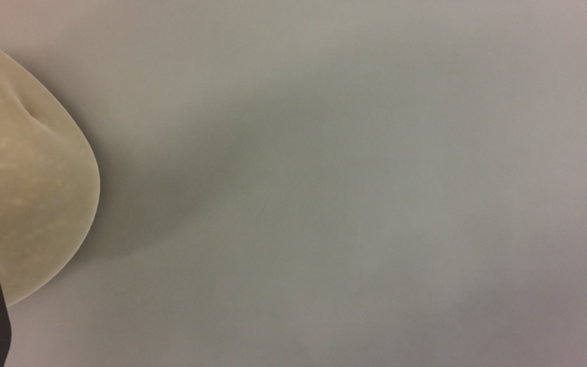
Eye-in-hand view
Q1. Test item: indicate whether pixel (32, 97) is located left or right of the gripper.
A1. Left.

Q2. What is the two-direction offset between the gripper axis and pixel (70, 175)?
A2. Left: 6.4 cm and down: 2.1 cm.

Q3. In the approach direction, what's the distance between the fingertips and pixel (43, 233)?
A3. 6.8 cm.

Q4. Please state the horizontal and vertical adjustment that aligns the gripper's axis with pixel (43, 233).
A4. Left: 6.8 cm and down: 3.1 cm.

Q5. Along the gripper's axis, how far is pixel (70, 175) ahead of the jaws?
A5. 7.9 cm.

